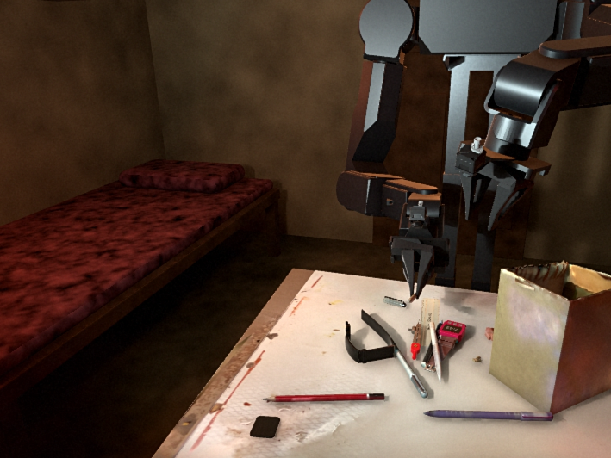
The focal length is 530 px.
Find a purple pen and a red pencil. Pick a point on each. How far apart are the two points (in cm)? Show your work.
Purple pen: at (470, 414), depth ≈ 67.5 cm
Red pencil: at (323, 398), depth ≈ 71.2 cm
Offset in the image plane ≈ 18.9 cm
Depth offset = 71.2 − 67.5 = 3.7 cm
Distance = √(offset in the image plane² + depth offset²) = √(18.9² + 3.7²) = 19.3 cm
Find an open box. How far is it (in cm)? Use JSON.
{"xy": [588, 318], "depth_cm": 64.5}
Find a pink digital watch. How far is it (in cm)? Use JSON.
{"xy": [458, 331], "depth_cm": 84.7}
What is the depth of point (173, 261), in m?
2.02
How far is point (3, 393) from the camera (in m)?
1.32
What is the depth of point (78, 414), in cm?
181.4
